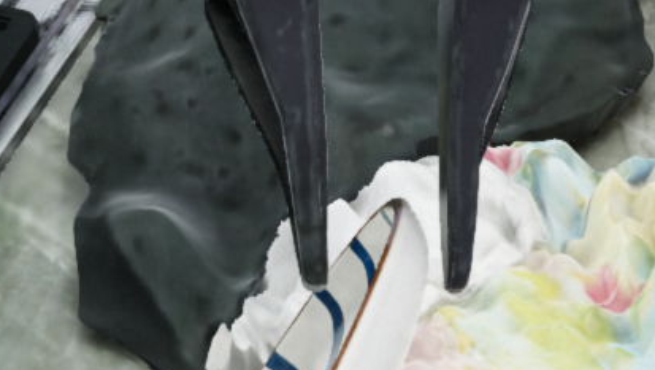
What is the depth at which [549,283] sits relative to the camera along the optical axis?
895 mm

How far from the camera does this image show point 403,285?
48.5 centimetres

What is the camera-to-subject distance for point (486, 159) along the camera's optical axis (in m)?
0.928

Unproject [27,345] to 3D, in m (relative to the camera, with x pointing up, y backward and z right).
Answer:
(-0.065, -0.939, -0.122)

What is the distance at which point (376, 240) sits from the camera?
0.572 metres

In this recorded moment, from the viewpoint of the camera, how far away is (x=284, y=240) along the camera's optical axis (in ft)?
3.141

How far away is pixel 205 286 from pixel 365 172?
3.09 inches

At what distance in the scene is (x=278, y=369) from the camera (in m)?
0.621

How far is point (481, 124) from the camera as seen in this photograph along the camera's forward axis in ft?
1.664

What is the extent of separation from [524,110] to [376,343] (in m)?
0.518

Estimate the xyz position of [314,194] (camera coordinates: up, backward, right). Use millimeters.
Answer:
(-2, -513, -3)

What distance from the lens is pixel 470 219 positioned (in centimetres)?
51.5

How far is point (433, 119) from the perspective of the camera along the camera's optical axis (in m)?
0.948

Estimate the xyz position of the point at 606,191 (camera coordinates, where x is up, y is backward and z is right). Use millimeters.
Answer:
(-2, -913, 109)

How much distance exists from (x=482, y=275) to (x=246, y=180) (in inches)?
5.15
